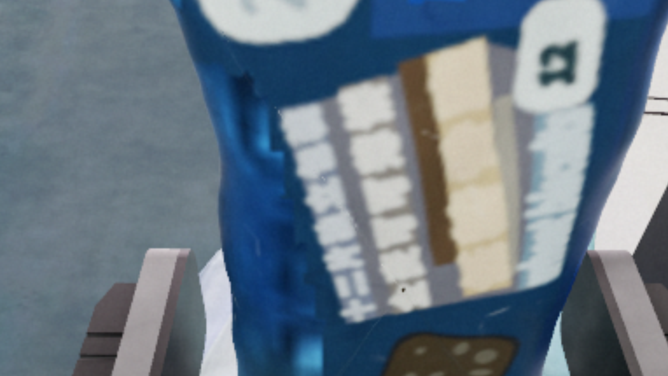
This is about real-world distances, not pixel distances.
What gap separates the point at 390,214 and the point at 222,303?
0.813 feet

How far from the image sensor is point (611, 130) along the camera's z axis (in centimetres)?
9.4

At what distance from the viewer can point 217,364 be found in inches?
12.38

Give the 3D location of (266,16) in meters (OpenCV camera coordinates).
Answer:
(-0.007, -0.019, 0.087)

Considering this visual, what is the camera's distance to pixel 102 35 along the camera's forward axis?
1.965 ft

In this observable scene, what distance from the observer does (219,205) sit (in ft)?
0.358

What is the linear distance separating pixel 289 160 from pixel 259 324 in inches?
1.32

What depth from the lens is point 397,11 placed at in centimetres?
8.4

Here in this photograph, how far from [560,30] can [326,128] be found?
0.029 metres

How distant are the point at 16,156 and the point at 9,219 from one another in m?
0.055

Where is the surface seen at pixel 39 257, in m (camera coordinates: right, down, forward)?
(-0.171, 0.041, 0.451)

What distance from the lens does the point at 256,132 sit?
0.094 meters

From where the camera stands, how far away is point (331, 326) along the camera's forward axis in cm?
11.3

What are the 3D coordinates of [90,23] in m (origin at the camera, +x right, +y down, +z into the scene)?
(-0.187, -0.125, 0.609)

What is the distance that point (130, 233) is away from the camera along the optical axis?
465mm

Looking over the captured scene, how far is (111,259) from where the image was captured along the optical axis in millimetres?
451
